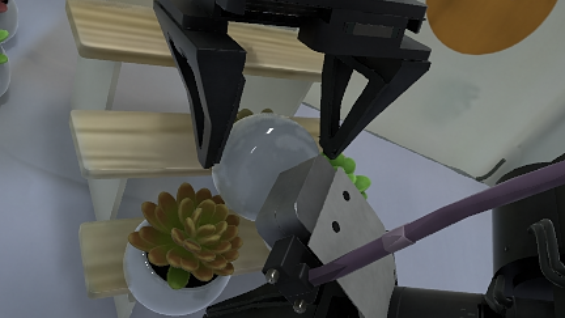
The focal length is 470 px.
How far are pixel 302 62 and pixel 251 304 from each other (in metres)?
0.20

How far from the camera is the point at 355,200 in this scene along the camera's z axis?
211 millimetres

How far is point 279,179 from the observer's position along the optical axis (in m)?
0.21

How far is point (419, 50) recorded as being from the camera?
0.23 m

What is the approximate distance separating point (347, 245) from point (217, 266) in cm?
8.8

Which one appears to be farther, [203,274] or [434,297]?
[203,274]

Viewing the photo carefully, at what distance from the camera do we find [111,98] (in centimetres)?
31.6

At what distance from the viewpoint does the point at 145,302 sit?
270mm

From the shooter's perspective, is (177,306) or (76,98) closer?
(177,306)

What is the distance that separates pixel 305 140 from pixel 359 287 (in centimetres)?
10.2

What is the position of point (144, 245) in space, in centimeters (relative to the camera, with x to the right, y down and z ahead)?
(-7.4, 4.7, 25.5)

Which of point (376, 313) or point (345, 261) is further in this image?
point (376, 313)

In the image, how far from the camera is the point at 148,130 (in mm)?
315

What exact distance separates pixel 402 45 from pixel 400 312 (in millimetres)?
129

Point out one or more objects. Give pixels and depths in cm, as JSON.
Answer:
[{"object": "orange-brown succulent", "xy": [164, 245], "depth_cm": 26.1}]

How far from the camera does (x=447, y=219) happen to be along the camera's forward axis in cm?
13.5

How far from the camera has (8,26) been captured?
42.0 centimetres

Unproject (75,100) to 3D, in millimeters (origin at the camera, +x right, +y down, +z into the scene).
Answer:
(-172, -49, 403)
